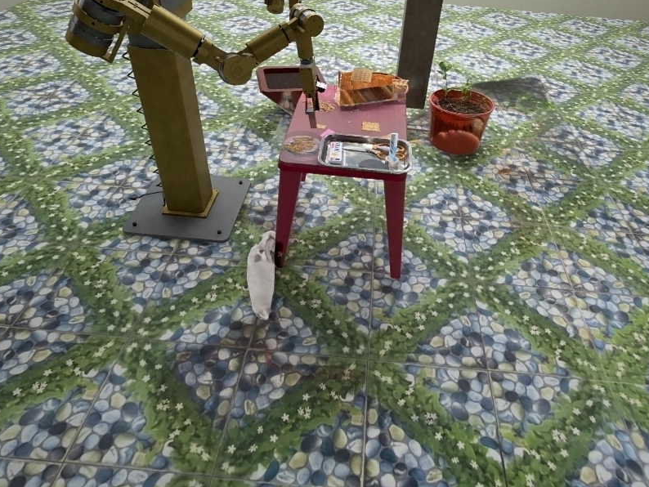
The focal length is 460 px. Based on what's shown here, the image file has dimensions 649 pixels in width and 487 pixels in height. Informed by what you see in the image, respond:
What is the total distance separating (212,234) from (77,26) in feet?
3.203

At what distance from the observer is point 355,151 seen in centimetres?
155.9

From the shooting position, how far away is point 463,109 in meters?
2.450

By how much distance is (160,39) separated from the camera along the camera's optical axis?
3.759 ft

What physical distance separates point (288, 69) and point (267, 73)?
0.128 metres

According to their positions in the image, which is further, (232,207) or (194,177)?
(232,207)

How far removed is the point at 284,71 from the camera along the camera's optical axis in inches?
106.48

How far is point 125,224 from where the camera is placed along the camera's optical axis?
198.3cm

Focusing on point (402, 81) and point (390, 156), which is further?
point (402, 81)

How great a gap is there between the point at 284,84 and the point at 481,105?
44.06 inches

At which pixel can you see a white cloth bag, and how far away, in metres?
(258, 274), 1.717 metres

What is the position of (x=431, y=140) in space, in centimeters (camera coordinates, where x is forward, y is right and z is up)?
(255.8, 60.7, 58.4)

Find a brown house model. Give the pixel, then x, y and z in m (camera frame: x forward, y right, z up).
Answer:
[369,86], at (1.835, 0.181, 0.641)

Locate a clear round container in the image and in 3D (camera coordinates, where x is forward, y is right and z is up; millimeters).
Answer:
[284,140], at (1595, -140, 357)

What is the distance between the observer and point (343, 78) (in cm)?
191.1

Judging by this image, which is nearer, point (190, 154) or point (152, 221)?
point (190, 154)

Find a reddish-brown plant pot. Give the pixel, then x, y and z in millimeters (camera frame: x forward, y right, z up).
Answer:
(452, 116), at (2321, 664, 660)

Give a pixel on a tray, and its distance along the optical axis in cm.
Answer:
[351, 157], 153.2 cm

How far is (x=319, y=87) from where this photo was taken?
150.8cm

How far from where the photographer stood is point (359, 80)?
5.993 ft

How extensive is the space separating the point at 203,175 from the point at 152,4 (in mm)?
740

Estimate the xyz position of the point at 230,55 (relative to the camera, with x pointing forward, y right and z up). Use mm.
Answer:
(1194, -246, 490)
